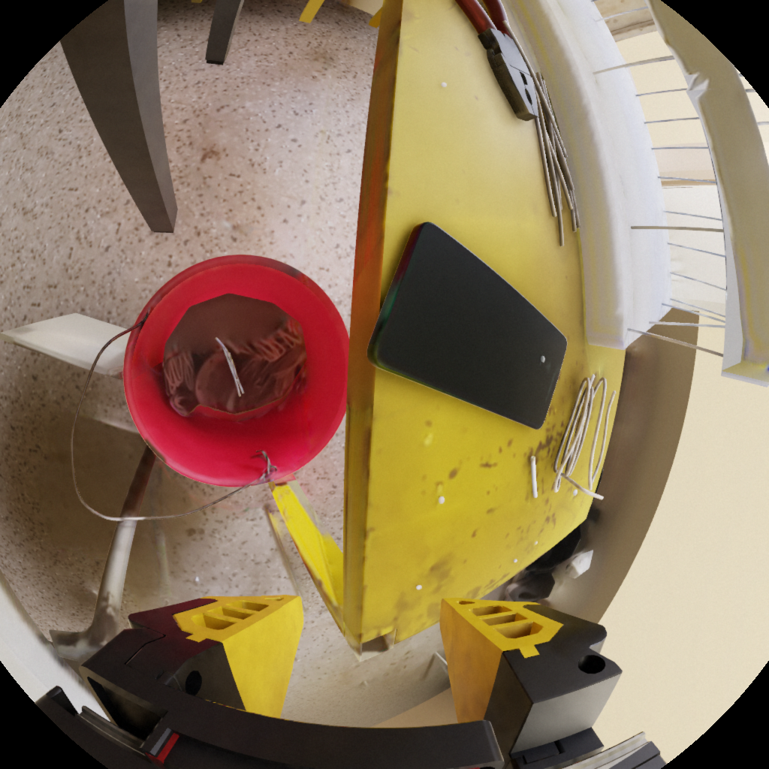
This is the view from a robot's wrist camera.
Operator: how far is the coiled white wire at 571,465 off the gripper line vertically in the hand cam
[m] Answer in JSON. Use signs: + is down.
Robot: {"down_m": -0.031}
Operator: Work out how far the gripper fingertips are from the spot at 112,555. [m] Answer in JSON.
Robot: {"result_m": 0.309}
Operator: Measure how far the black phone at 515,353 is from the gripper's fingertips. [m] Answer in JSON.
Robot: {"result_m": 0.149}
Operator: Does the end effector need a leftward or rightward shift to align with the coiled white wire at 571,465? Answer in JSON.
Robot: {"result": "right"}
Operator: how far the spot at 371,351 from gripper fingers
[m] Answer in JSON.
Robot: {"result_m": 0.103}
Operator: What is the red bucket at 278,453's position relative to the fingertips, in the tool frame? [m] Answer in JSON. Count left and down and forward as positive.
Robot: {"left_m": 0.135, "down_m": -0.012, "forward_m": 0.308}
